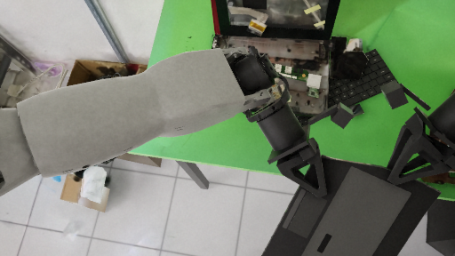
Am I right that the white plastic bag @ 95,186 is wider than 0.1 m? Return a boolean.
false
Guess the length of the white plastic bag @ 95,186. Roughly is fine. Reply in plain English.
0.1 m or so.
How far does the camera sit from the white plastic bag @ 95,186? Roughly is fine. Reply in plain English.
I'd say 1.2 m.
